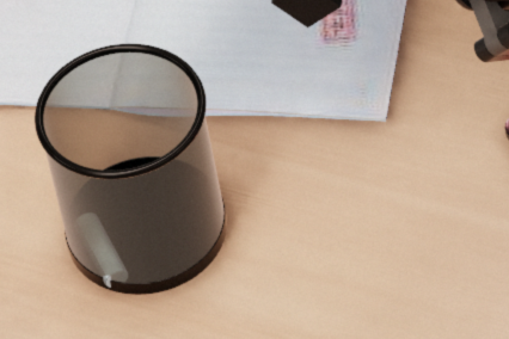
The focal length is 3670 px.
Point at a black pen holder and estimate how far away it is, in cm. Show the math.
Position in the image: (123, 173)
Edge pixels: (102, 46), (169, 289)
Apparent size = sqrt((169 - 102)^2 + (289 - 46)^2) = 252 px
Actual size: about 13.0 cm
Depth = focal length * actual size / apparent size = 3670 * 13.0 / 252 = 189.3 cm
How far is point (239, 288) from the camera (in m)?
1.873
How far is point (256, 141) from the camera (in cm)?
193.6
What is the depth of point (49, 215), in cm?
191.3
